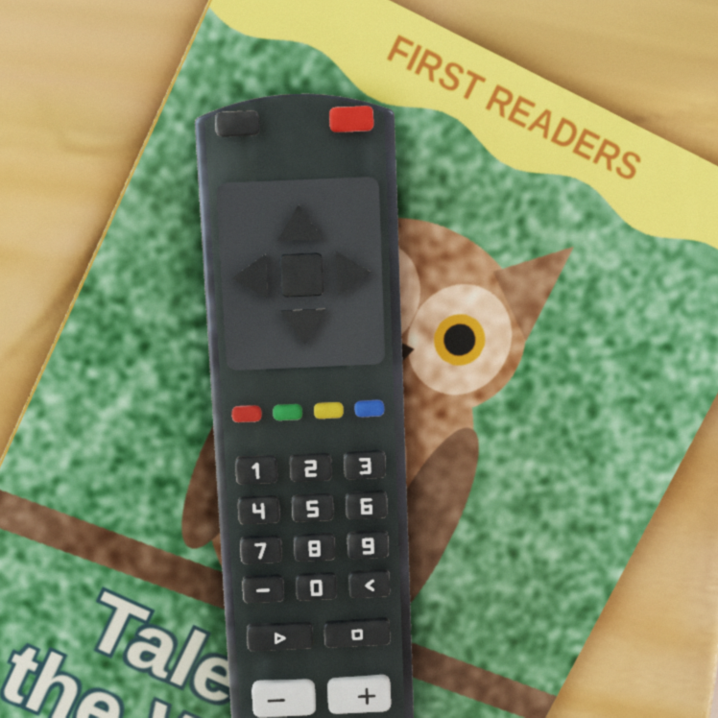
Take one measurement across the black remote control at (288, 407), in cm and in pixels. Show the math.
True size ≈ 3.7 cm
Edge pixels: (212, 410), (403, 404)
Size in the image = sqrt((403 - 212)^2 + (410 - 404)^2) = 191 px
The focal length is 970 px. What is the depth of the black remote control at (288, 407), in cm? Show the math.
Depth = focal length * true size / size in the image = 970 * 3.7 / 191 = 18.8 cm
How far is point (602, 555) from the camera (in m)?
0.205
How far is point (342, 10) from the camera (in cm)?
19.1
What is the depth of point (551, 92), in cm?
19.4
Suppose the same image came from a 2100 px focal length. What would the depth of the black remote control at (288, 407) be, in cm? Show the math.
Depth = focal length * true size / size in the image = 2100 * 3.7 / 191 = 40.7 cm
